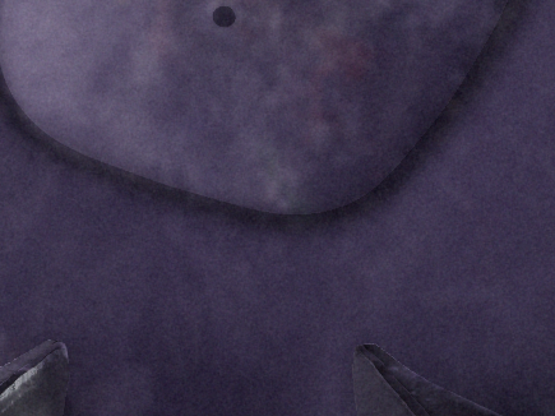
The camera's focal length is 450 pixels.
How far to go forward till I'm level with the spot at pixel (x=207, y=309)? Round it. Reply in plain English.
Still 0.06 m.
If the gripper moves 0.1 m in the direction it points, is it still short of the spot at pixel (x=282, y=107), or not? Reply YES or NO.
NO
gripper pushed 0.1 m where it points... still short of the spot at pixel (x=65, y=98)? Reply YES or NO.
NO
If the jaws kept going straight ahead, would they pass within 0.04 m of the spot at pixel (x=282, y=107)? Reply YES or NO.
NO
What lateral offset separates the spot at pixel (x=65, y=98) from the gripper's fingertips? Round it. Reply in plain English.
0.07 m left or so.
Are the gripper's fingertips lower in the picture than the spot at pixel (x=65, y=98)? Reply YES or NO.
YES.
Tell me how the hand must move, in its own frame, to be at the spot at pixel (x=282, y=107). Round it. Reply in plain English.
The gripper should go 0.03 m right, 0.09 m up and 0.05 m forward.
